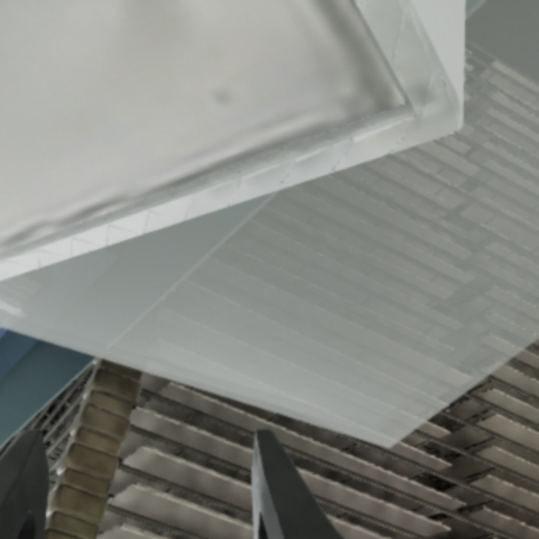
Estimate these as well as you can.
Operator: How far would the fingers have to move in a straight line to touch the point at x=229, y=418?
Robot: 36.3 centimetres
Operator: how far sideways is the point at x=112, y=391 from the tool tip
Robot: left 3.8 centimetres
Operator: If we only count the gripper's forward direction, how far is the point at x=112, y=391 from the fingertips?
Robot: 22.6 centimetres
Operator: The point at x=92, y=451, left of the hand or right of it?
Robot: left
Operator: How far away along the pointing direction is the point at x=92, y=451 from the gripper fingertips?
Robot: 18.9 centimetres
